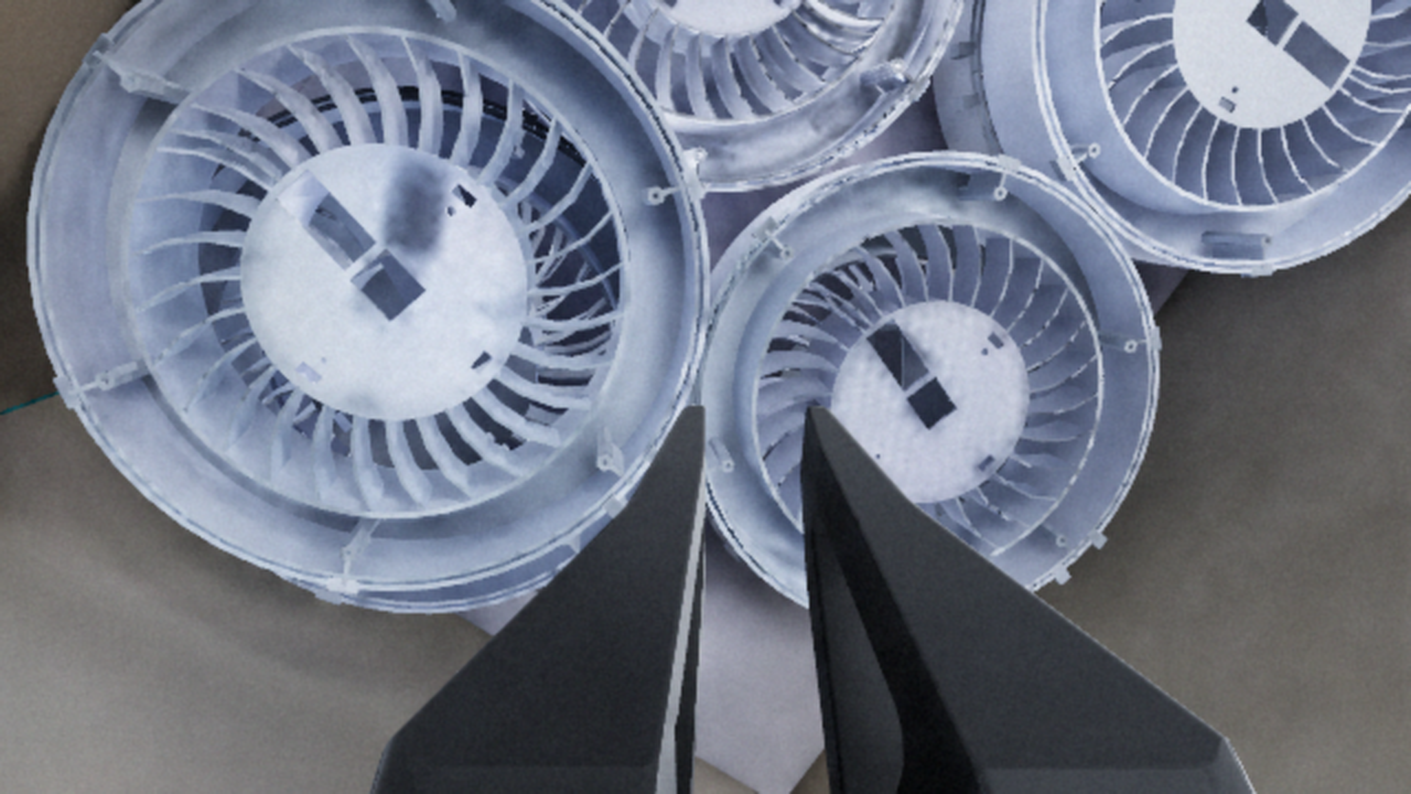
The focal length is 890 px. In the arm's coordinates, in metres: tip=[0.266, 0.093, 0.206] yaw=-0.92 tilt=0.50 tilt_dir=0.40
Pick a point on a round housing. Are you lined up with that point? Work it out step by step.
Round housing: at (340, 530)
Going straight down, the gripper lands at: (672, 323)
Gap right in the image ≈ -0.097 m
Gap up in the image ≈ -0.058 m
Image right, in the arm's axes = (cos(yaw), sin(yaw)) = (cos(-0.92), sin(-0.92)) = (0.606, -0.796)
Image up, in the arm's axes = (-sin(yaw), cos(yaw)) = (0.796, 0.606)
Move = gap right × image right + gap up × image up = -0.097 × (0.606, -0.796) + (-0.058) × (0.796, 0.606) = (-0.105, 0.042) m
New position = tip + move = (0.266, 0.093) + (-0.105, 0.042) = (0.161, 0.135) m
Length of the move = √((-0.105)² + 0.042²) = 0.113 m
Lined up (within 0.02 m)? 0.113 ≥ 0.02, so no
